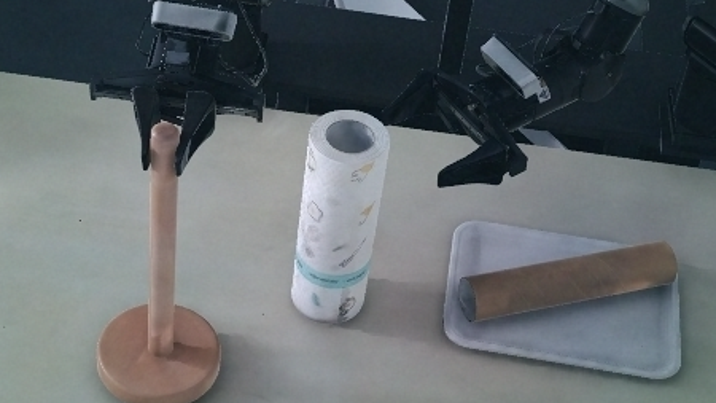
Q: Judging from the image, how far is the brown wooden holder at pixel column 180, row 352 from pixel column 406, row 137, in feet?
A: 1.6 ft
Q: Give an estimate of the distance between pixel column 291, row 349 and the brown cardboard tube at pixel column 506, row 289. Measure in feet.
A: 0.8 ft
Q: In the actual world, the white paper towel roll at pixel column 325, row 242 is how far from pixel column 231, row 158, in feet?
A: 1.0 ft
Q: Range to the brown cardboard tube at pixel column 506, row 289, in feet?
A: 5.2 ft
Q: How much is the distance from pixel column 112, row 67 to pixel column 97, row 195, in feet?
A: 4.6 ft
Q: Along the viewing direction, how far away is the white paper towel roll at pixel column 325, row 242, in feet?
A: 4.9 ft
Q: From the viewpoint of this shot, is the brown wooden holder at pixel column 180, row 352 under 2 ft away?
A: No
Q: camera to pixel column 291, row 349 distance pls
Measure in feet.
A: 5.1 ft
